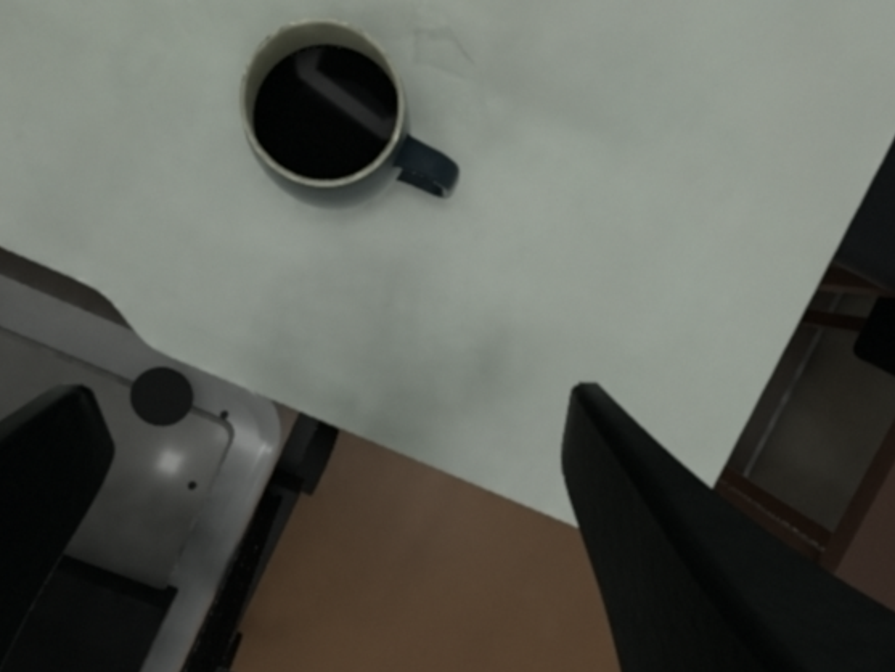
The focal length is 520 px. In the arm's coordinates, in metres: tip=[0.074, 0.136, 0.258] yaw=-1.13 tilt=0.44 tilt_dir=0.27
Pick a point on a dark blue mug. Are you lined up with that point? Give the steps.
Dark blue mug: at (315, 114)
Spot straight below the gripper: (361, 301)
Offset right in the image ≈ -0.023 m
Offset up in the image ≈ 0.107 m
Image right, in the arm's axes = (cos(yaw), sin(yaw)) = (cos(-1.13), sin(-1.13)) = (0.427, -0.904)
Image up, in the arm's axes = (-sin(yaw), cos(yaw)) = (0.904, 0.427)
Move = offset right * image right + offset up * image up = -0.023 * (0.427, -0.904) + 0.107 * (0.904, 0.427) = (0.087, 0.066) m
Target = tip + move = (0.074, 0.136) + (0.087, 0.066) = (0.161, 0.202) m
Length of the move = sqrt(0.087^2 + 0.066^2) = 0.109 m
Lined up (within 0.02 m)? 0.109 >= 0.02, so no
